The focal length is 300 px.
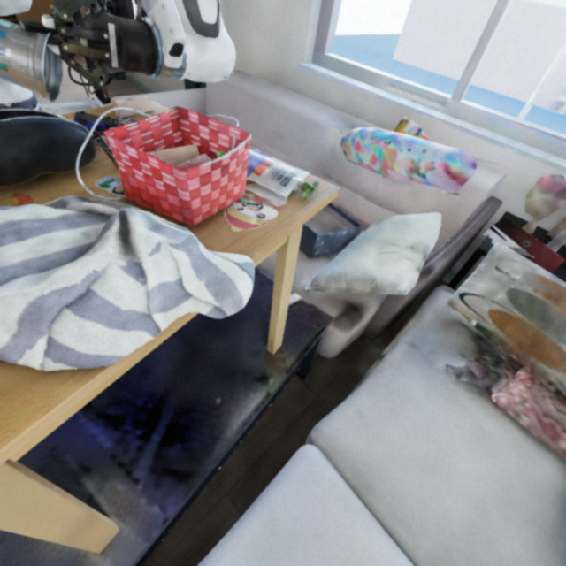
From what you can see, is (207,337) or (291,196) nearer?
(291,196)

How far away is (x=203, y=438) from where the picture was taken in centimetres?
69.6

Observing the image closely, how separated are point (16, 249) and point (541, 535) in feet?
3.44

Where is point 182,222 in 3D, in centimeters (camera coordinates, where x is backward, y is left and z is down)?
(-38.8, 13.2, -7.9)

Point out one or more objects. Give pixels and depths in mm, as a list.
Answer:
- white pillow (391, 271): 969 mm
- snack packet (270, 169): 479 mm
- red checkered container (189, 186): 329 mm
- pink mottled cushion (542, 421): 788 mm
- grey striped cloth (77, 271): 230 mm

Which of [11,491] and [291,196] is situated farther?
[291,196]

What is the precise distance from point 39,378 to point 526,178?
5.685 ft

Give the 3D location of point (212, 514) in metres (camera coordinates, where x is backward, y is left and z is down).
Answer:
(-0.918, 0.218, 0.717)

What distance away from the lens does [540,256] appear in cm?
105.7

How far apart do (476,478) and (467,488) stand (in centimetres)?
3.8

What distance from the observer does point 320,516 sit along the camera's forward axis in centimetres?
61.5

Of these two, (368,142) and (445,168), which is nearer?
(445,168)

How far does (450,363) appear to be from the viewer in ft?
3.02

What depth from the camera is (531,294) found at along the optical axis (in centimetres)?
89.4

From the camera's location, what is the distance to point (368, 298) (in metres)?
1.18

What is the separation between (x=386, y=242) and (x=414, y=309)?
658 millimetres

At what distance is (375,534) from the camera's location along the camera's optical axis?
2.002 feet

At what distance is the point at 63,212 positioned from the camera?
281mm
